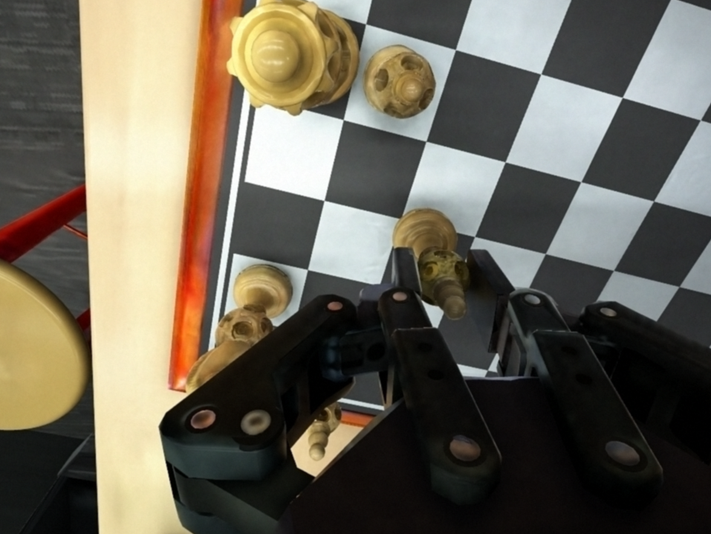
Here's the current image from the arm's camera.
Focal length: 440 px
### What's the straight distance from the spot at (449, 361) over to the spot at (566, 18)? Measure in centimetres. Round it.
17

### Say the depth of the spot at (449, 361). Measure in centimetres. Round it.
9

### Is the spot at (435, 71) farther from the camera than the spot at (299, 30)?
Yep

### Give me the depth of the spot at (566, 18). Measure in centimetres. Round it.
18

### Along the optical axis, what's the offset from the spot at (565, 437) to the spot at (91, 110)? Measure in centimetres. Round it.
14

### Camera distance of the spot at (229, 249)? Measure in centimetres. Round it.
23

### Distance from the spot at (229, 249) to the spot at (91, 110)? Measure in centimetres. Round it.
10

